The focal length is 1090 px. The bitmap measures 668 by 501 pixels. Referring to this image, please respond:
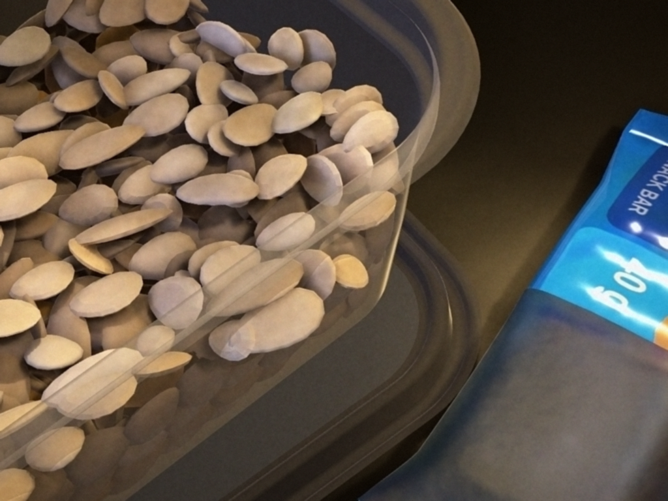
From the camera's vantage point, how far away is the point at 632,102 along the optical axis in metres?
0.291

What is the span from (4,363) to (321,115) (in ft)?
0.269

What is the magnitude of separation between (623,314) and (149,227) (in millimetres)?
106

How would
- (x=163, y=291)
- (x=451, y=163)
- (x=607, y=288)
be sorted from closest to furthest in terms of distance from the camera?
(x=163, y=291) → (x=607, y=288) → (x=451, y=163)

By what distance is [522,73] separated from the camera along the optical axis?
301mm

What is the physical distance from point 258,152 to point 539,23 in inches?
4.37

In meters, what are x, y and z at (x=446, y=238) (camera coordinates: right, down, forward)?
(0.028, -0.003, 0.273)

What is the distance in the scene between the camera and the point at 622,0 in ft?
1.024

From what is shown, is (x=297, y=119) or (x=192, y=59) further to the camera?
(x=192, y=59)

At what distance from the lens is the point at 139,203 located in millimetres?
240

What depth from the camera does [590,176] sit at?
11.01 inches

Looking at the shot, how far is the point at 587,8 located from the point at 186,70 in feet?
0.409

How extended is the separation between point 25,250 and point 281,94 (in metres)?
0.067

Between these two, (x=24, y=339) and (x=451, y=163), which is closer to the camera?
(x=24, y=339)

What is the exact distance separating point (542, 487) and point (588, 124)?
4.31 inches

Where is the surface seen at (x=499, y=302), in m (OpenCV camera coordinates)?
(0.040, 0.012, 0.262)

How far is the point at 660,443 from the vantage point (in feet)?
0.735

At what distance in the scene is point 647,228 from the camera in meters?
0.251

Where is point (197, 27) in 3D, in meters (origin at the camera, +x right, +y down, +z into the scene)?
(-0.033, -0.054, 0.264)

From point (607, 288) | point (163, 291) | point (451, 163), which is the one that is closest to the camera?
point (163, 291)

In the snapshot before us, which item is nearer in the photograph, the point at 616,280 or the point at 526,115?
the point at 616,280

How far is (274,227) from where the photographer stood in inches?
8.62

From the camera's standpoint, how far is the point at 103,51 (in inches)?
10.51
